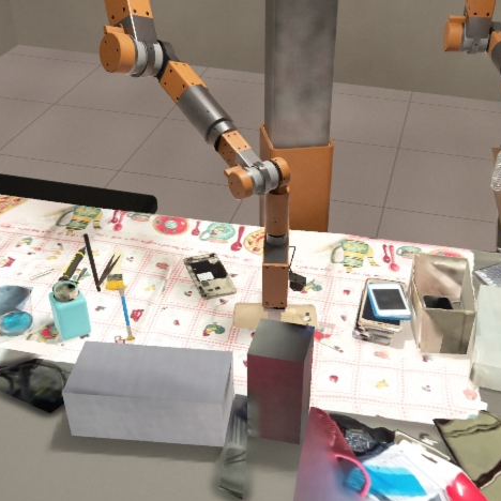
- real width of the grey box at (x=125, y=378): 5.9 inches
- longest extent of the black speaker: 7.4 inches
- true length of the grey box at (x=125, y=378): 10.0 inches
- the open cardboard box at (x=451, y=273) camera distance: 57.0 inches
